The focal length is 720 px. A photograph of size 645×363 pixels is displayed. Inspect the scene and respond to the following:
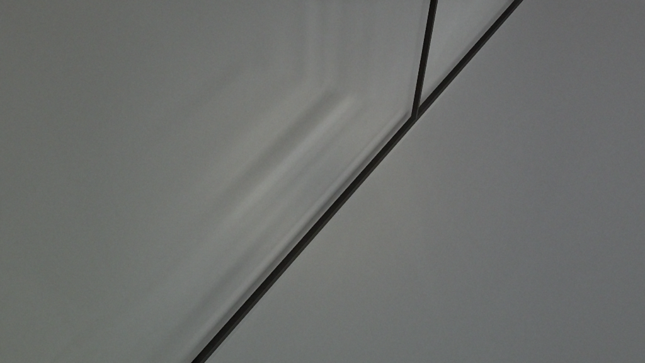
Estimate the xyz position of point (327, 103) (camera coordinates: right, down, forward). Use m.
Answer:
(0.002, -0.031, 0.288)

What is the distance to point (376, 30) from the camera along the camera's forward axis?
29.4cm

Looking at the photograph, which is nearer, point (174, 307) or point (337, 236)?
point (174, 307)

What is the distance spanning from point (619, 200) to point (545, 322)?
0.079m

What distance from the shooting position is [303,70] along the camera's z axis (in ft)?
0.842

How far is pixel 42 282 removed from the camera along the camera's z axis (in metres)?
0.189

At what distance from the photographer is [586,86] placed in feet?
1.249

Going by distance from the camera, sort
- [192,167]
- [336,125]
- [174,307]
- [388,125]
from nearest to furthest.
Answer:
[192,167] < [174,307] < [336,125] < [388,125]

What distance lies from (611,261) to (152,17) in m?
0.228

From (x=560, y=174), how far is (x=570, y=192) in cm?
1.1

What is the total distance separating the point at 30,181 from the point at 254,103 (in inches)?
3.46

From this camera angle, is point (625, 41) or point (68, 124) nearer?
point (68, 124)

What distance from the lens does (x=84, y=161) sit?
0.180 meters

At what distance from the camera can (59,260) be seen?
0.191 metres

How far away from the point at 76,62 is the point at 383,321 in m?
0.174

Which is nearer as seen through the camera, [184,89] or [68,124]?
[68,124]

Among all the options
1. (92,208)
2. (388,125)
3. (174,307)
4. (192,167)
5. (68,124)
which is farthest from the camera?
(388,125)

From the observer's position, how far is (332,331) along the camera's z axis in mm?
288

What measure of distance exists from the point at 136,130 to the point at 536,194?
0.207 meters

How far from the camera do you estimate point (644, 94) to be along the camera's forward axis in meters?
0.378

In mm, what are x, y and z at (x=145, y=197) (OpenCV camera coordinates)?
(-52, 5, 211)

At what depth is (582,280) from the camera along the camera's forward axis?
305 mm

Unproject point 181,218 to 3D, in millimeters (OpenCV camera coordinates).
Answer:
(-46, 12, 234)
